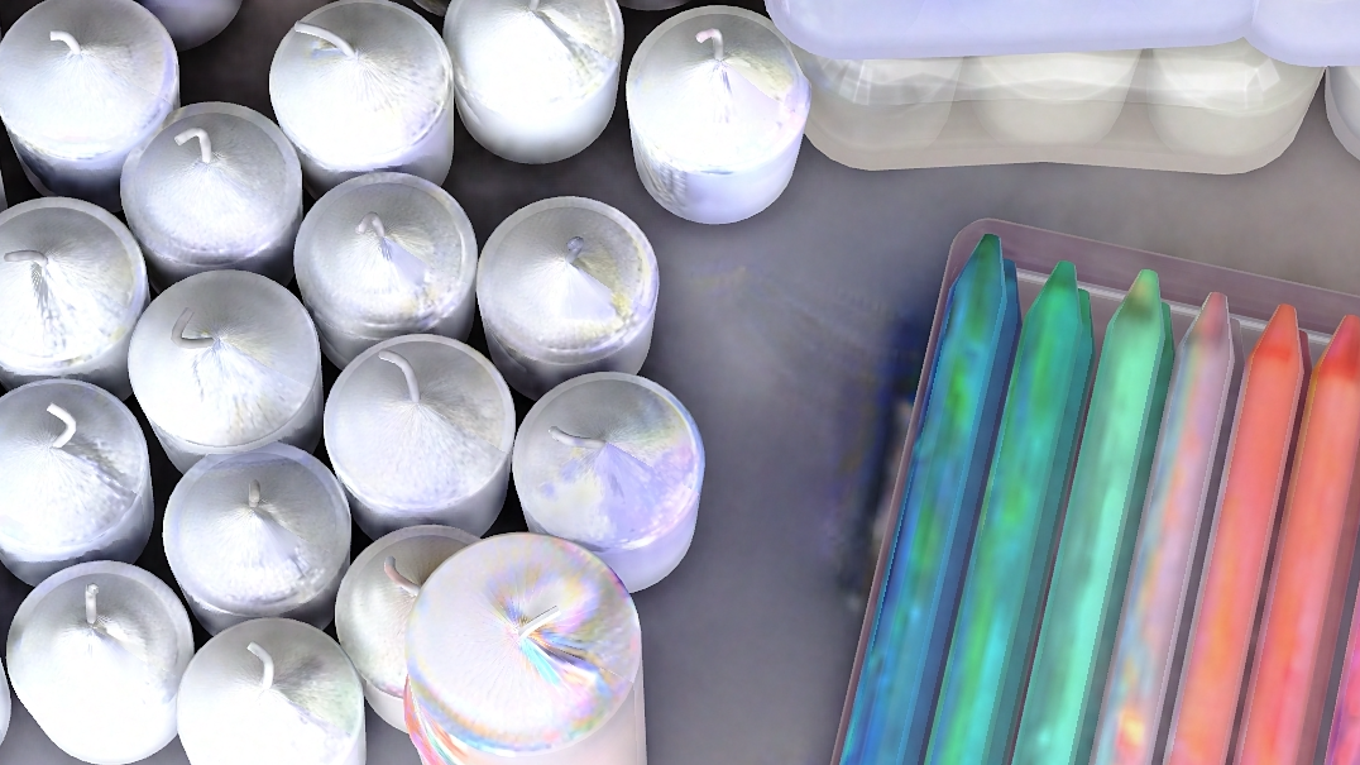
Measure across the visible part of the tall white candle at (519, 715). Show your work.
Physical size ≈ 4.7 cm
Endpoints: (404, 721), (644, 710)
Size in the image = √((644 − 404)² + (721 − 710)²) = 240 px
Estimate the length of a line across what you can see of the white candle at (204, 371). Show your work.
Physical size ≈ 3.9 cm
Endpoints: (131, 383), (320, 353)
Size in the image = √((320 − 131)² + (383 − 353)²) = 191 px
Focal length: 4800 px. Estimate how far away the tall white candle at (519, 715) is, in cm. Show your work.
Depth = focal length × physical size / size in the image = 4800 × 4.7 / 240 = 94.0 cm
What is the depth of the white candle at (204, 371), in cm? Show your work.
Depth = focal length × physical size / size in the image = 4800 × 3.9 / 191 = 98.0 cm
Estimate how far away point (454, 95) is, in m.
1.026
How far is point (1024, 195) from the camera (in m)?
1.032
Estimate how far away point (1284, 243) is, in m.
1.029
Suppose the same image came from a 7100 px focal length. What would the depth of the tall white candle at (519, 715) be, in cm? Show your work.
Depth = focal length × physical size / size in the image = 7100 × 4.7 / 240 = 139.0 cm
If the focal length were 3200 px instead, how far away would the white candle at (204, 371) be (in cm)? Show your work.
Depth = focal length × physical size / size in the image = 3200 × 3.9 / 191 = 65.3 cm
